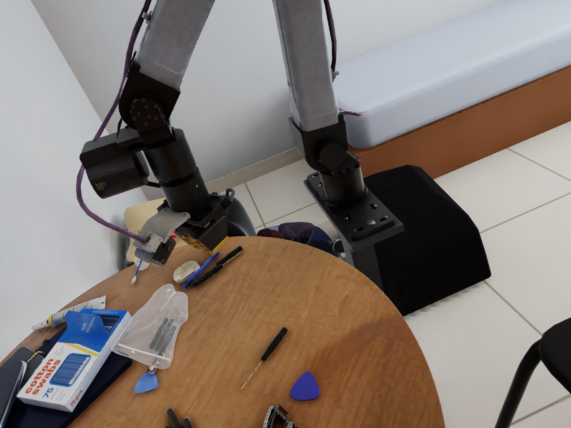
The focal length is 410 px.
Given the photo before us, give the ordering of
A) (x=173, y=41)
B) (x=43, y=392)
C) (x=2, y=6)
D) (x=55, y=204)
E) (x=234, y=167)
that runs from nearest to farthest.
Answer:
1. (x=173, y=41)
2. (x=43, y=392)
3. (x=55, y=204)
4. (x=2, y=6)
5. (x=234, y=167)

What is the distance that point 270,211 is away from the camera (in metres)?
2.097

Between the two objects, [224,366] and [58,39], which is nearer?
[224,366]

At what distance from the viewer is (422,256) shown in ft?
4.381

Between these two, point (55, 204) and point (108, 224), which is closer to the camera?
point (108, 224)

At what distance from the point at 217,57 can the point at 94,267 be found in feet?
4.078

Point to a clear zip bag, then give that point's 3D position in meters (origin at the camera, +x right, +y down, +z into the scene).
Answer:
[155,320], at (-0.172, 0.141, 0.545)

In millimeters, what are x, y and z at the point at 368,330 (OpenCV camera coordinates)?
(92, 130, 460)

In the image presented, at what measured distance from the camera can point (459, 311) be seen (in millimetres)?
1338

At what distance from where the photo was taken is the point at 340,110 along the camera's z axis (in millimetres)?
661

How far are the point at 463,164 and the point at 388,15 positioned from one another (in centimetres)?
89.5

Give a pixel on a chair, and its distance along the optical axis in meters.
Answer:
(567,340), 0.687 meters

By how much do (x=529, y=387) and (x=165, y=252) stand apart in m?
1.064

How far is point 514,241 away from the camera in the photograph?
4.935 ft

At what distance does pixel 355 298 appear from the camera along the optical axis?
50.1 centimetres

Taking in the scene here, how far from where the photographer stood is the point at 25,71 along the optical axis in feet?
4.406

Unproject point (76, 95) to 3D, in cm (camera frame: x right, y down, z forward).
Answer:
(-90.9, -51.7, 179.5)

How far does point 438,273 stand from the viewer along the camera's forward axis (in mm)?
1350

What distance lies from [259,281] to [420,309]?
3.206ft
